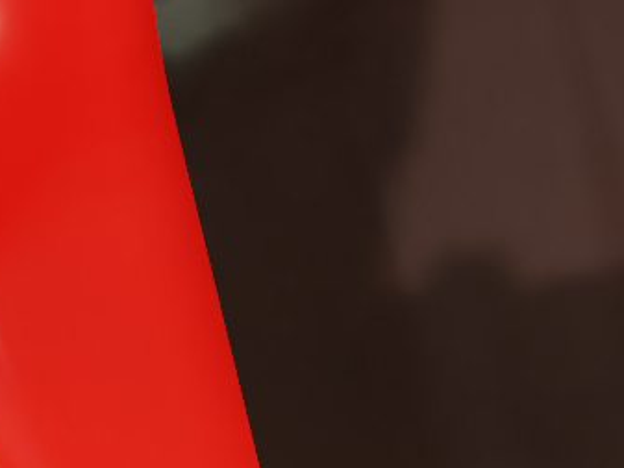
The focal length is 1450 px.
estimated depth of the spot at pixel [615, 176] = 75 mm
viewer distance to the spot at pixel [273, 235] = 77 mm
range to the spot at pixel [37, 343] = 88 mm
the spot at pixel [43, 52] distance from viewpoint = 81 mm
